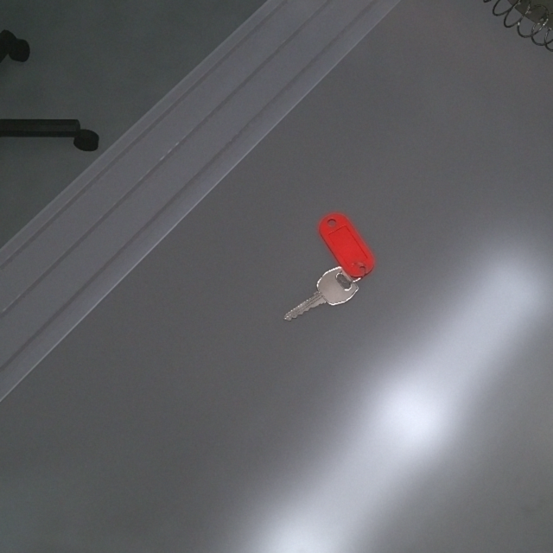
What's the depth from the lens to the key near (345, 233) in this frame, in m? It's about 0.40 metres away.
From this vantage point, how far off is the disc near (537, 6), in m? Depth: 0.44 metres.
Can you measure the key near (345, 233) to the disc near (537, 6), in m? roughly 0.23 metres
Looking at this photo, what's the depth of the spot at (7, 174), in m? Roughly 1.42 metres.
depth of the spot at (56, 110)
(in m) The camera is 1.48 metres from the spot at (56, 110).
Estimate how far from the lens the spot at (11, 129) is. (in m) I'd say 1.33 metres.
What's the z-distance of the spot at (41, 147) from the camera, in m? 1.44 metres from the camera.
